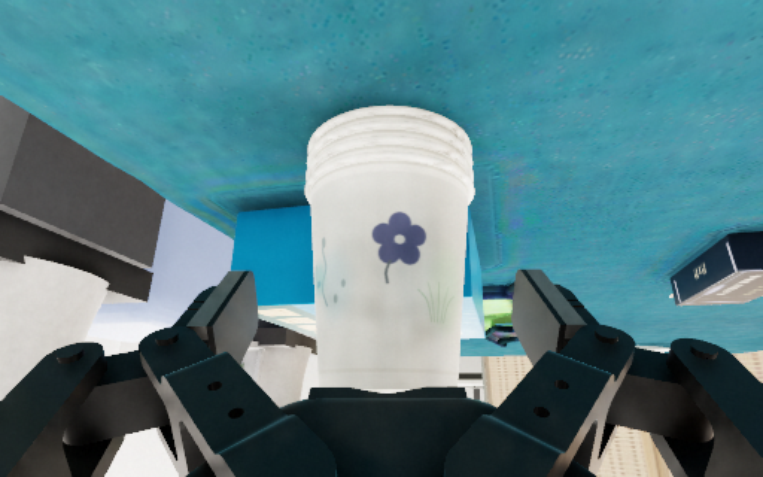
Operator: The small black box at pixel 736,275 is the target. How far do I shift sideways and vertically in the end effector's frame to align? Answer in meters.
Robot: In the tool frame, pointing the fingers straight at the small black box at pixel 736,275 calls for a shift of 0.231 meters right and 0.054 meters down.
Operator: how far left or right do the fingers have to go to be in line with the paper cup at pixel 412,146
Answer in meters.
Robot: I need to move sideways to line up with the paper cup at pixel 412,146, and the move is 0.010 meters right.
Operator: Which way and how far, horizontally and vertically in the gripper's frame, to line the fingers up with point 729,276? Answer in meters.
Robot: The in-plane displacement from the gripper axis to point 729,276 amounts to 0.229 meters right and 0.056 meters down.
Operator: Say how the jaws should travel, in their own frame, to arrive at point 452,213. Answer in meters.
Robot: In the gripper frame, the offset from the fingertips to point 452,213 is 0.026 meters right, 0.019 meters up and 0.024 meters forward.
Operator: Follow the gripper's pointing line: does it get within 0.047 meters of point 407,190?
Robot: Yes
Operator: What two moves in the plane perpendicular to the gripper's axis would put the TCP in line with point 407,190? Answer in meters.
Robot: Aligning the claw with point 407,190 in the end effector's frame takes 0.008 meters right and 0.030 meters up.
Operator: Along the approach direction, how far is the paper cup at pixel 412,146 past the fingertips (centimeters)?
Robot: The forward distance from the fingertips along the approach axis to the paper cup at pixel 412,146 is 3.0 centimeters.
